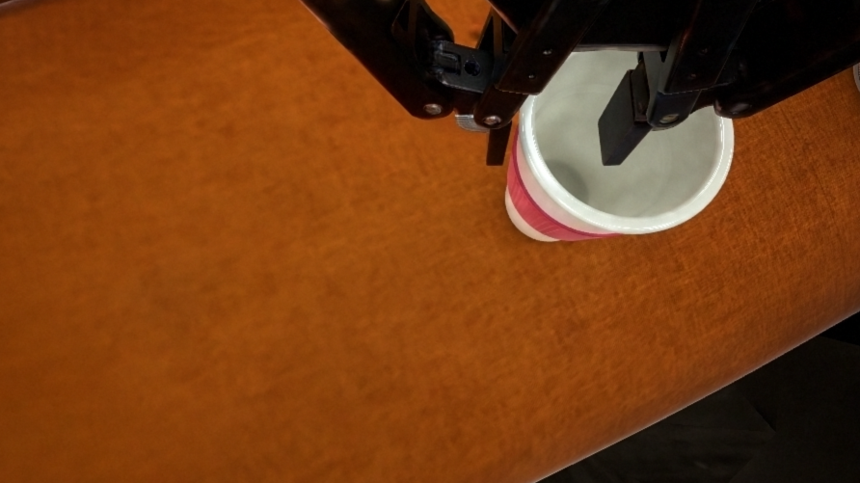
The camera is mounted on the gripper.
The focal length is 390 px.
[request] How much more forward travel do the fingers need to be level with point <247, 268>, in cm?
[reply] About 14.0 cm.
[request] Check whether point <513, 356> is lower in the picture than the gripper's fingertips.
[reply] Yep.
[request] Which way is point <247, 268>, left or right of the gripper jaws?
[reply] Left.
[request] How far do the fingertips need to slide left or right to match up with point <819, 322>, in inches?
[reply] Right by 11.1 in.
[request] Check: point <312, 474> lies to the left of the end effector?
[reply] Yep.
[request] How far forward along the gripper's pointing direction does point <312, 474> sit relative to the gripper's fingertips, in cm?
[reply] About 17.5 cm.
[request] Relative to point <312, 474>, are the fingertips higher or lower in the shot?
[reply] Higher.
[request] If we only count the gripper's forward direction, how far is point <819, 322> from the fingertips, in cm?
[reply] About 22.8 cm.
